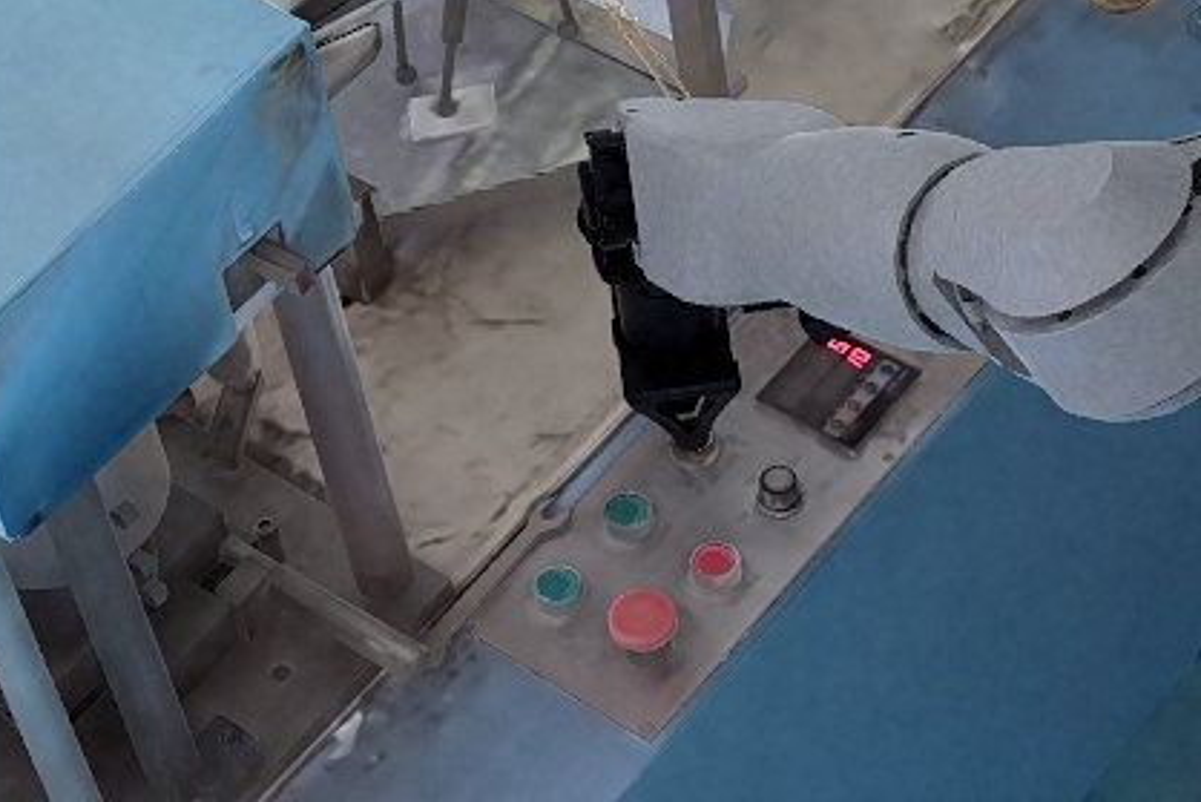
What's the red stop button located at <647, 625>'s width, in m? Return JSON.
Answer:
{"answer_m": 0.04}
